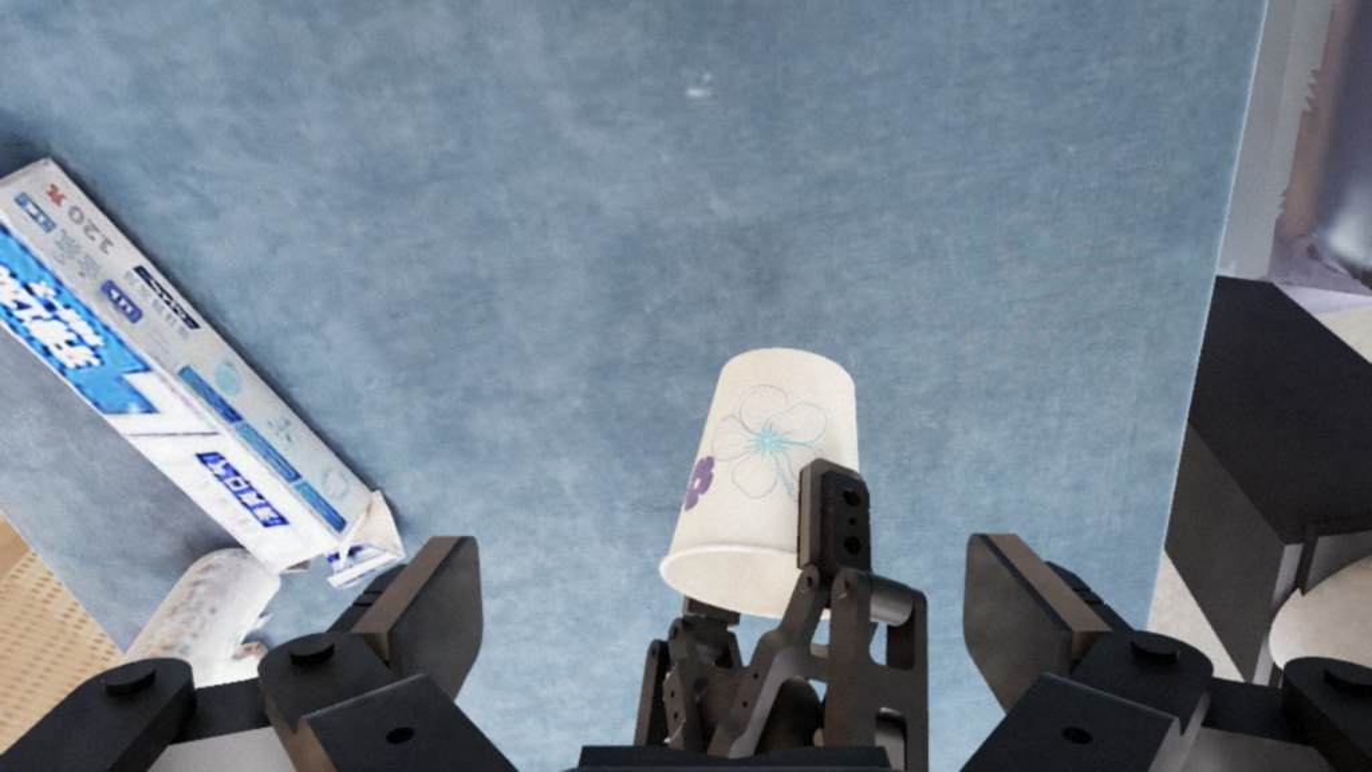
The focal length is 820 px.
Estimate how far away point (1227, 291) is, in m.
0.707
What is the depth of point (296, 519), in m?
0.443
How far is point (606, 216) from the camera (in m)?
0.387
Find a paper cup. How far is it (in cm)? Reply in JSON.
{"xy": [744, 493], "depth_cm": 27.0}
